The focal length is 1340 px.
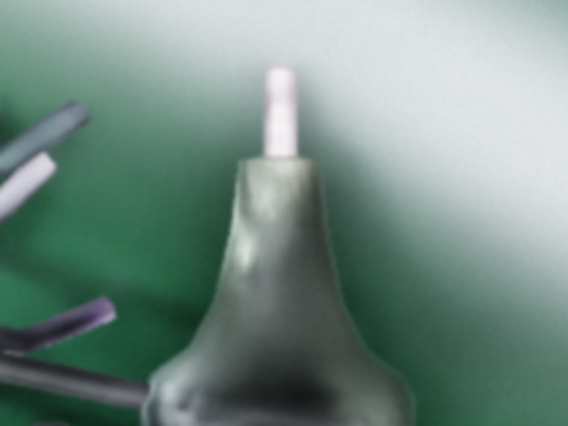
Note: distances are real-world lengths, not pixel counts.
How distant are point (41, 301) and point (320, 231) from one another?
3.3 centimetres

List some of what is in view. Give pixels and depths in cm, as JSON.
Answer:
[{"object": "dark bell-shaped cone", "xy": [223, 408], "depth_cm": 11.8}]

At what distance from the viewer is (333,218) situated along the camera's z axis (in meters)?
0.14

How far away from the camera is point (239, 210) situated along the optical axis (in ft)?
0.42

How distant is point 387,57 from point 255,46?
0.042ft

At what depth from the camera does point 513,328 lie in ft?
0.46

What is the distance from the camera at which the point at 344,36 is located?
5.10 inches

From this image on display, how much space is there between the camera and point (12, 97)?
0.435 feet

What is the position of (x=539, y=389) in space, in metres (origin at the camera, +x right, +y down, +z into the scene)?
(0.027, 0.019, 0.144)

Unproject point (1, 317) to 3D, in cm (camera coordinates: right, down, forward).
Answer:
(-3.0, 1.1, 14.2)

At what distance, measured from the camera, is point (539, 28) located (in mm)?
129

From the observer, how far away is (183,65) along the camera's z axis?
5.16 inches

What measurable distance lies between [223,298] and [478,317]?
0.098 feet

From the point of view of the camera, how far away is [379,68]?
0.429 ft
